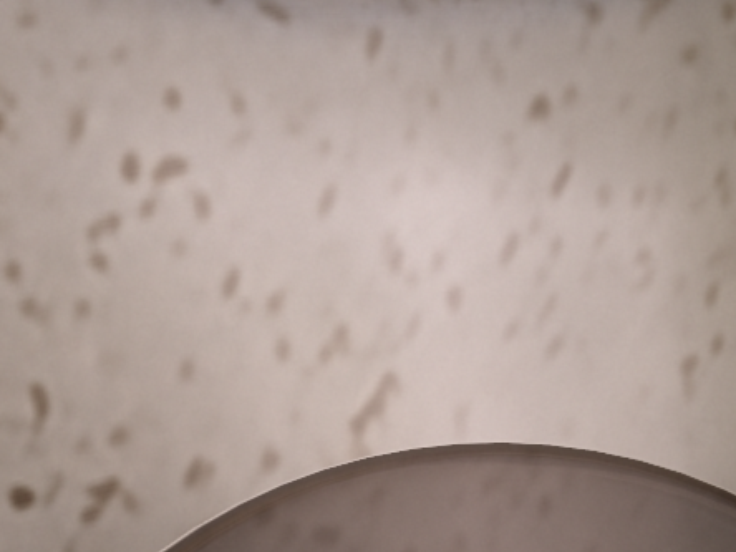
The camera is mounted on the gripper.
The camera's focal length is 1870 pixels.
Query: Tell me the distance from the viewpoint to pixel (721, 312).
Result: 400mm
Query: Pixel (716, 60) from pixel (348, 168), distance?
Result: 91mm
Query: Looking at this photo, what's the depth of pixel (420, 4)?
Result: 357mm
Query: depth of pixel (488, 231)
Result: 369mm
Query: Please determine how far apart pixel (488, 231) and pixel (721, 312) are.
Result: 64mm
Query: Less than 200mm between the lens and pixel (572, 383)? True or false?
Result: false
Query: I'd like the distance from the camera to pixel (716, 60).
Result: 394mm
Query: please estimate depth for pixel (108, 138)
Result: 328mm
